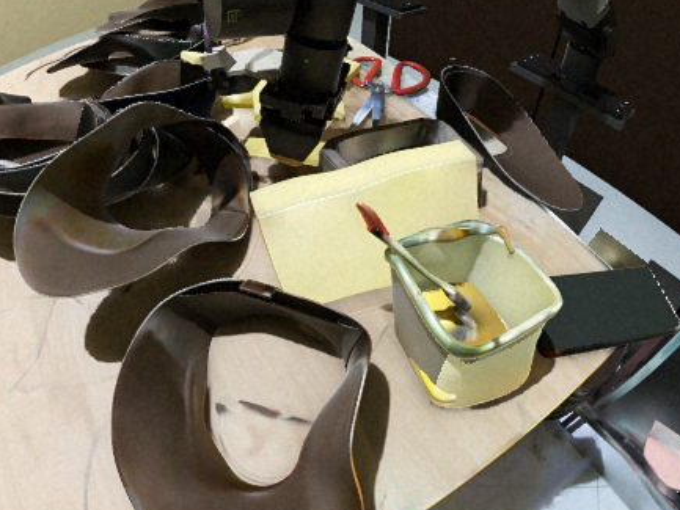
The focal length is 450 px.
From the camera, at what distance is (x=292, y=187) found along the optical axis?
317mm

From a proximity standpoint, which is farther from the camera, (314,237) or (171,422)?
(314,237)

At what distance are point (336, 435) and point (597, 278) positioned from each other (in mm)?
282

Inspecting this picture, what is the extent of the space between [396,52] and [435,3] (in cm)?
34.8

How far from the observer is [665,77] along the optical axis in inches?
40.66

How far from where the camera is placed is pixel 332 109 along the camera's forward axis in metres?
0.39

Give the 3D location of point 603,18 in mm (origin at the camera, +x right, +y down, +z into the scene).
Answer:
(364, -323, 480)

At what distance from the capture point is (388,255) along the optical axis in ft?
0.94

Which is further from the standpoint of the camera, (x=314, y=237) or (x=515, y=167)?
(x=515, y=167)

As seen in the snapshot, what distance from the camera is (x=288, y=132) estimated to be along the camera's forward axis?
15.90 inches

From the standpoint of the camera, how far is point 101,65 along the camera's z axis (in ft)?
1.92

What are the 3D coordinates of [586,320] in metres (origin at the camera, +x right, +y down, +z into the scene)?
(0.208, 0.058, 0.337)

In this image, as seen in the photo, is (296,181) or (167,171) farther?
(167,171)

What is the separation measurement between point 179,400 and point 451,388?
181 mm

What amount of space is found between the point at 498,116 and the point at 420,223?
10.68 inches

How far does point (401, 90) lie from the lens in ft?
1.84

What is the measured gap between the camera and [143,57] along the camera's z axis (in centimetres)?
52.4
